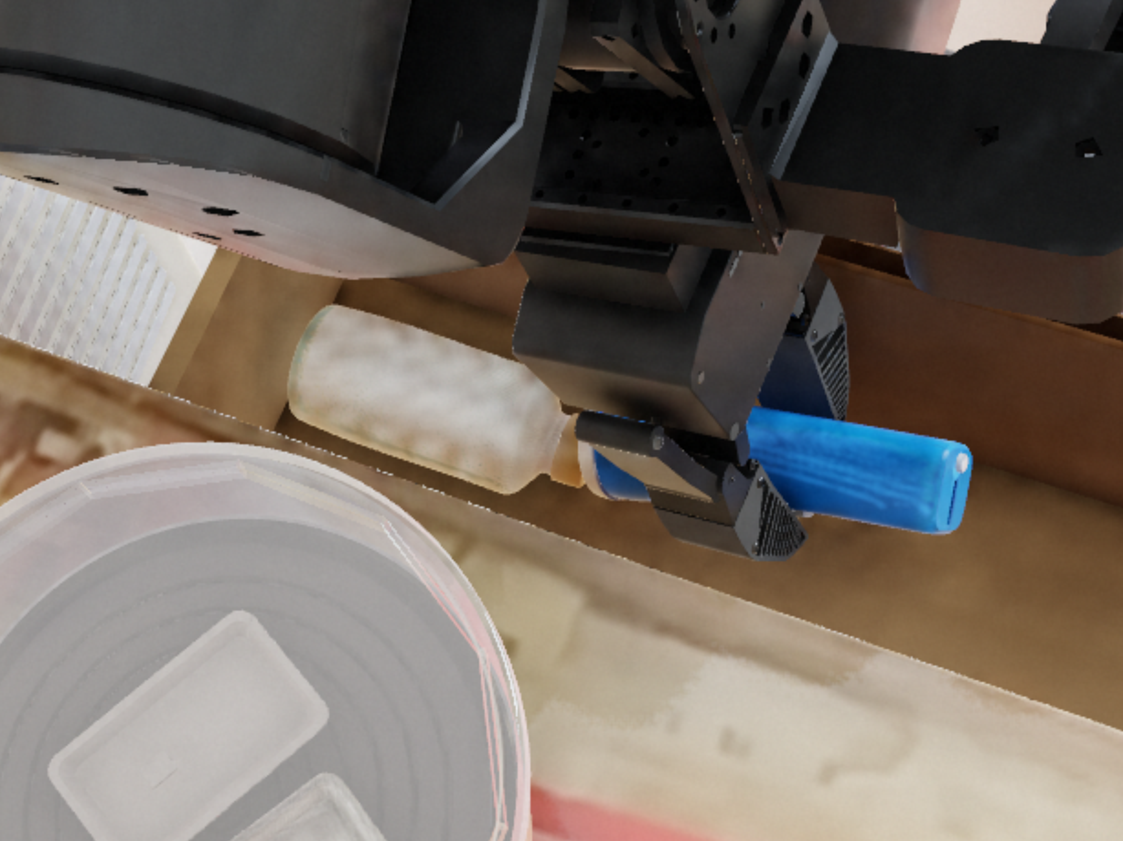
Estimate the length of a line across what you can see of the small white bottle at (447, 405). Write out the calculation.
Real span ~ 10.8 cm
Edge pixels: (294, 353), (557, 444)
Apparent span = sqrt((557 - 294)**2 + (444 - 353)**2) = 278 px
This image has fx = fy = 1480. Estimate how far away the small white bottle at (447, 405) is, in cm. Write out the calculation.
Distance = focal length * real span / apparent span = 1480 * 10.8 / 278 = 57.5 cm
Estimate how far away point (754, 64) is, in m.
0.31
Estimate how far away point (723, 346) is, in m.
0.38
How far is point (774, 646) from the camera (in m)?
0.41
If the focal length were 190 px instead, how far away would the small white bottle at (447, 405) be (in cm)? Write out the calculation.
Distance = focal length * real span / apparent span = 190 * 10.8 / 278 = 7.4 cm
